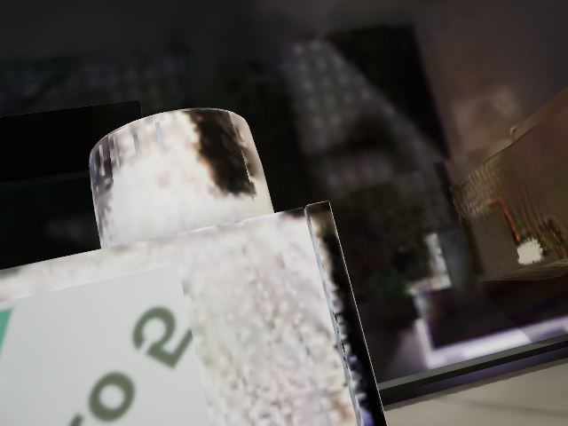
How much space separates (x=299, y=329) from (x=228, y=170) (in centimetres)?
5.7

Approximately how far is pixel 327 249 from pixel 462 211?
67.0 cm

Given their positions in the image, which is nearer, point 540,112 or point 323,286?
point 323,286

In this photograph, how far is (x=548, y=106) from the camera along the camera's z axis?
789mm

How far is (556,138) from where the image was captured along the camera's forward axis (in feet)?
1.950

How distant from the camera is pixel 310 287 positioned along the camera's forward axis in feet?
0.605

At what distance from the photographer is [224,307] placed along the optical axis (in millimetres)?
180

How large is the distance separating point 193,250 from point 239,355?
3.2 centimetres

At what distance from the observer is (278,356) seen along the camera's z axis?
17.9 cm

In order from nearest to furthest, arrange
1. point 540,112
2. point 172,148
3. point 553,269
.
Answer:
point 172,148 → point 553,269 → point 540,112

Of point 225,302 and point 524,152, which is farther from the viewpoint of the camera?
point 524,152

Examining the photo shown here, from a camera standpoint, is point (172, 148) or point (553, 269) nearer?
point (172, 148)

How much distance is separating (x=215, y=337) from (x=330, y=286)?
0.036 meters

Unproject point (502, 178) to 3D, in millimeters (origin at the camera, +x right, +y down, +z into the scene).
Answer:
(241, -38, 703)

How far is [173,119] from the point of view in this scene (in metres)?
0.204

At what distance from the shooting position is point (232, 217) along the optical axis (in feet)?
0.657

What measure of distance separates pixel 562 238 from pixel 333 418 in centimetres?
52.4

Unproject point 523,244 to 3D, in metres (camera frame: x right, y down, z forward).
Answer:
(0.262, 0.034, 0.696)

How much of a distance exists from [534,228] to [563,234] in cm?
4.3

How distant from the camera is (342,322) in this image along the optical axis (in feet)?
0.601

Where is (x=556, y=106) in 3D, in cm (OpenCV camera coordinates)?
(33.0, -12.9, 77.3)

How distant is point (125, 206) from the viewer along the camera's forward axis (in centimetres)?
20.0

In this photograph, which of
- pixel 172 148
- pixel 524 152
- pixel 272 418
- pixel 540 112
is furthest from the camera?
pixel 540 112
